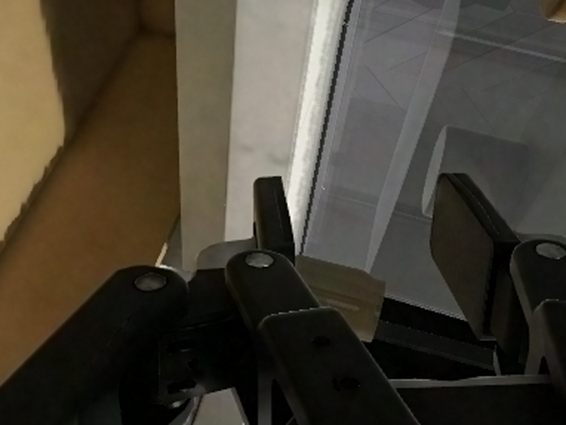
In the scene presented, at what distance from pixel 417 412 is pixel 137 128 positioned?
1.856ft

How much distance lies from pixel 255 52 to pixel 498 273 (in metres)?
0.233

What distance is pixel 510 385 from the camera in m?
0.098

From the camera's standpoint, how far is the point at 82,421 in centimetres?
9.2

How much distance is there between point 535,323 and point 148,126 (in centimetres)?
55.5

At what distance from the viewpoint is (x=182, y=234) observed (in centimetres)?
54.2

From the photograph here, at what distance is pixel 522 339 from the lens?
0.429 ft

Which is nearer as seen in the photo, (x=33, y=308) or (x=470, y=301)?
(x=470, y=301)

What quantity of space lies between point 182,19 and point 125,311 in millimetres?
302

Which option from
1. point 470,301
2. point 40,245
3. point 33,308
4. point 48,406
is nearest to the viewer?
point 48,406

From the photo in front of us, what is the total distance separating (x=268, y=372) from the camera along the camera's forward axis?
0.099 m

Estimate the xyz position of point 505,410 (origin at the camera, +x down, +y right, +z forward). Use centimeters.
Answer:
(2.5, 2.8, 9.4)

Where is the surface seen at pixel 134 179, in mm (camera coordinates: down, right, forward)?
(-27, -125, 593)

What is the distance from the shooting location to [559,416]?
0.305 feet

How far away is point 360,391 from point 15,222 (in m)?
0.513

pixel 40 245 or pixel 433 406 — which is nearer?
pixel 433 406

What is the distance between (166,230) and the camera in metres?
0.565

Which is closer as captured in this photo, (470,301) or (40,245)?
(470,301)

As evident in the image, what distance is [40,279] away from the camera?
1.727ft

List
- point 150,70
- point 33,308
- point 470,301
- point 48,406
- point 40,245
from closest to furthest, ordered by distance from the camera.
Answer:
point 48,406 < point 470,301 < point 33,308 < point 40,245 < point 150,70

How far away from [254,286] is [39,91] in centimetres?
46.6

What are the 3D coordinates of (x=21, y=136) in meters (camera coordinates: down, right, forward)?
(-0.056, -0.195, 0.522)

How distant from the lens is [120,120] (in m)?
0.634
